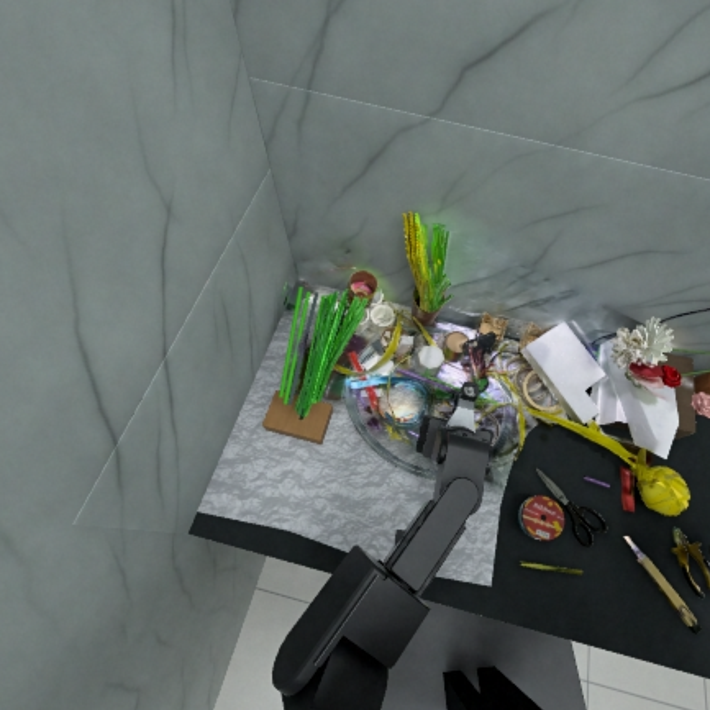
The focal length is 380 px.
Question: Not the pixel distance, the real one: how far is the white artificial flower seen at x=635, y=345 from the tan utility knife seen at x=694, y=627, in m?
Answer: 0.513 meters

Question: width of the large white block seen at x=561, y=363, in m?
Answer: 0.104 meters

Question: the large white block seen at x=561, y=363 or the white artificial flower seen at x=635, y=345 nearer to camera
Answer: the white artificial flower

